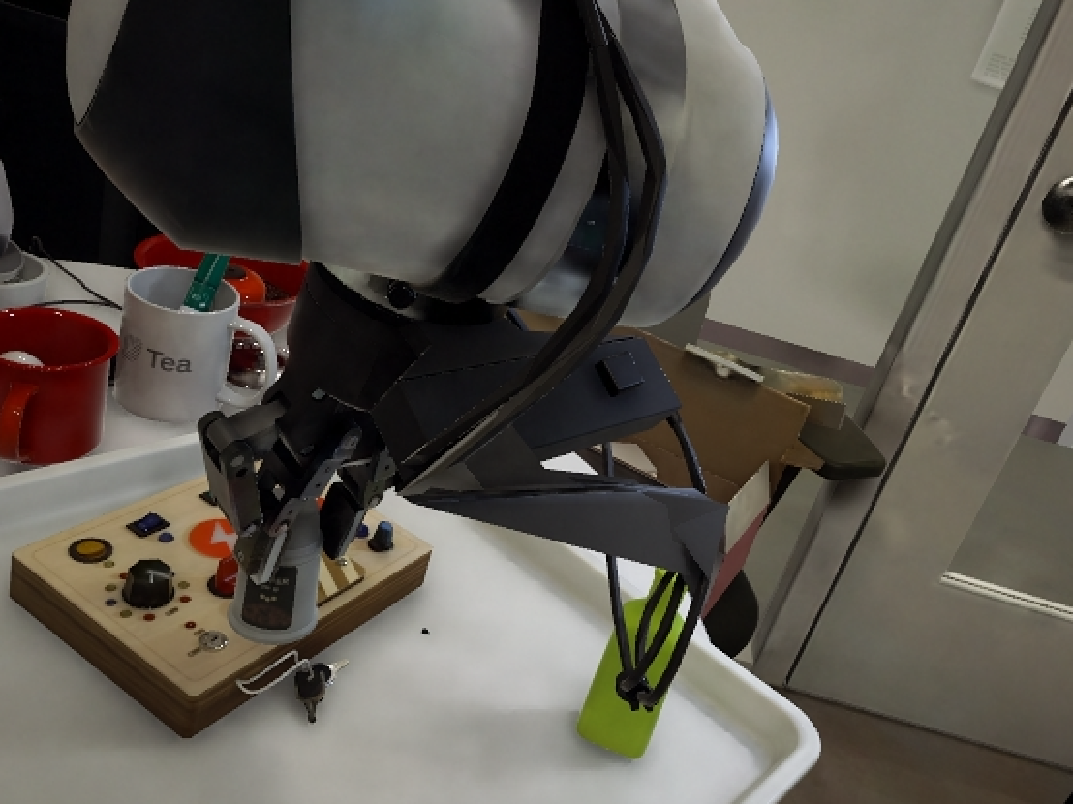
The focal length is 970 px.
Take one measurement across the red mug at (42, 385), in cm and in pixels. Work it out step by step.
Actual span: about 11.4 cm
Edges: (42, 308), (42, 464)
Span in the image = 464 - 308 = 156 px
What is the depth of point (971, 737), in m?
1.820
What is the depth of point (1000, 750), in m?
1.846
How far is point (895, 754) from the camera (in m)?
1.756
